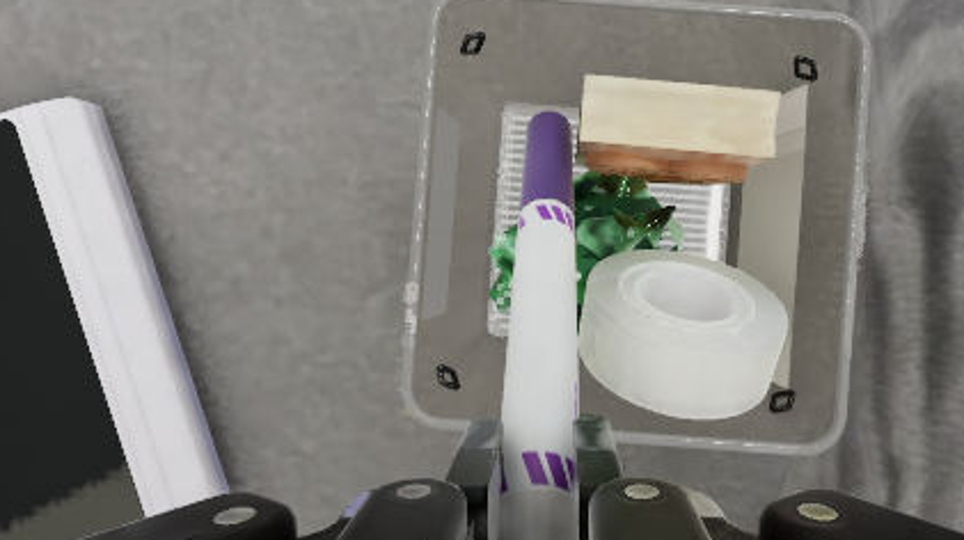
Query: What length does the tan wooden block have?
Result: Approximately 5.1 centimeters
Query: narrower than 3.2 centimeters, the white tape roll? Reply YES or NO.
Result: NO
